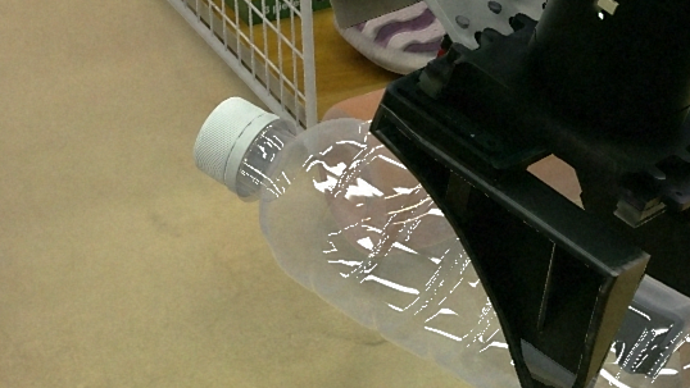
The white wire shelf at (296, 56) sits 1.72 meters from the camera.
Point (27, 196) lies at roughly 1.65 meters from the camera.
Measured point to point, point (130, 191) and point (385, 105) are 0.40 meters apart.
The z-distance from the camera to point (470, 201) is 1.26 meters.
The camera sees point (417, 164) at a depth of 1.27 meters.
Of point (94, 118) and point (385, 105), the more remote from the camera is point (94, 118).
